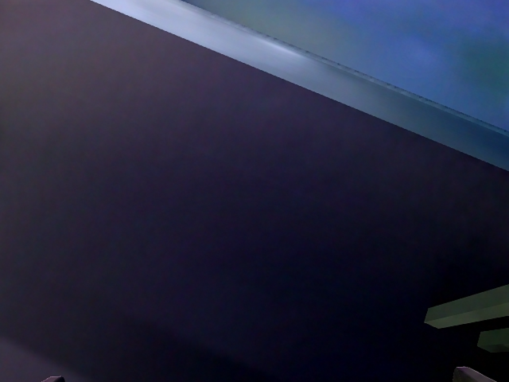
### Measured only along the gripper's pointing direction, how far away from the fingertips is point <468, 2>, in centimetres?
Approx. 20.7 cm

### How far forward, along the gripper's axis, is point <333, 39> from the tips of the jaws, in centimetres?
Approx. 18.6 cm

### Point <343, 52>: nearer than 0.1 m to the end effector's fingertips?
No

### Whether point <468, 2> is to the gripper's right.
Yes

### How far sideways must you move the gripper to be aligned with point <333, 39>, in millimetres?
Right: 43 mm

